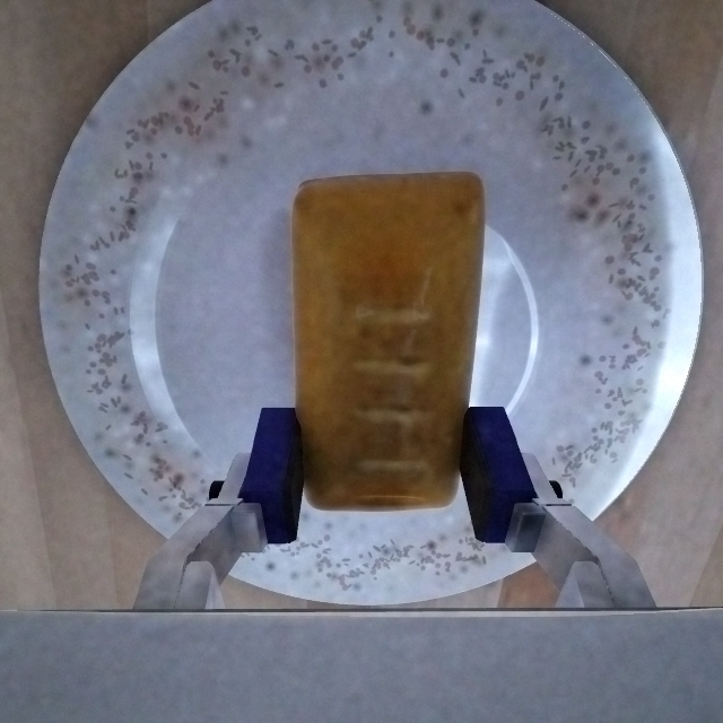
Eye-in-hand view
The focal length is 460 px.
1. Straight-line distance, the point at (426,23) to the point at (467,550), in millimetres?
211
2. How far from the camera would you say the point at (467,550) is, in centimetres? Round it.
21
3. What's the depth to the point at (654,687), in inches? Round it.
3
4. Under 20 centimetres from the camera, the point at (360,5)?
Yes
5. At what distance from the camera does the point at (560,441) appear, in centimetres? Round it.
20
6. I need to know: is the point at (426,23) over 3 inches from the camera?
Yes
